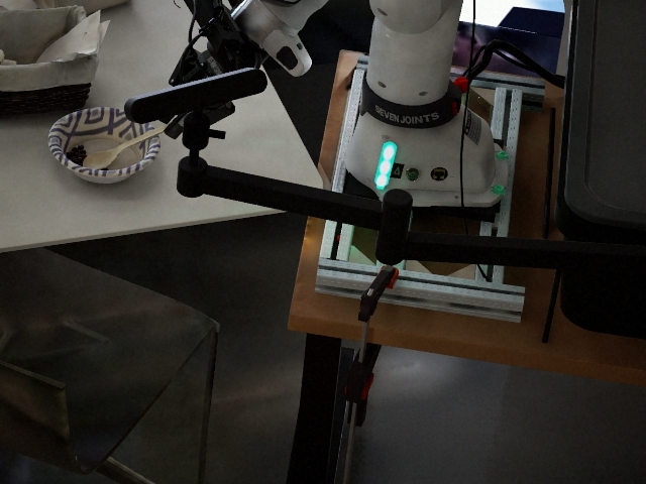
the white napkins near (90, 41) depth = 11.6 ft.
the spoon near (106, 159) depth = 11.4 ft.
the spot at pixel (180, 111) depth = 9.8 ft.
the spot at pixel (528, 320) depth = 11.0 ft.
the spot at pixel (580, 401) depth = 14.0 ft.
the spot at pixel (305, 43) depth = 14.1 ft.
